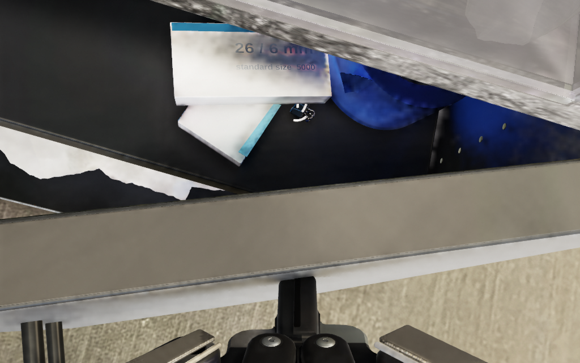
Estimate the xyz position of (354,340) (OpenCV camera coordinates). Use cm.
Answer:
(1.7, 4.1, 17.8)

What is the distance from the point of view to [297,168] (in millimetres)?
522

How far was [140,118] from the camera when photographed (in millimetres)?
505

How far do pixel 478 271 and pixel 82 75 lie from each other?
734mm

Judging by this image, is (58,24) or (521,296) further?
(521,296)

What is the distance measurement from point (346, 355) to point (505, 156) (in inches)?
11.78

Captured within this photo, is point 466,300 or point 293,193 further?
point 466,300

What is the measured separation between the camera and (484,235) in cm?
17.3

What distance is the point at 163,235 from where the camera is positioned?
156 millimetres

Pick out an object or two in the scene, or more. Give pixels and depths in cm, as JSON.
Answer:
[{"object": "flat panel", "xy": [380, 223], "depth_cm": 16.7}]

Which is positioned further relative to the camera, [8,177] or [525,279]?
[525,279]

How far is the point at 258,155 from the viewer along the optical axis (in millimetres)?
518

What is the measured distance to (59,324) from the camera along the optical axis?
334 mm

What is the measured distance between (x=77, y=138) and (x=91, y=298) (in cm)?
36.2

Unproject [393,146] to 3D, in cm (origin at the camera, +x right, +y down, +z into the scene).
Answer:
(8.1, -2.8, 54.3)

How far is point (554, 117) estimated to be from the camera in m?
0.17

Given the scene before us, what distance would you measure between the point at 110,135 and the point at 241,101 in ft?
0.32

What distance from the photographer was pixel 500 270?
105.9cm
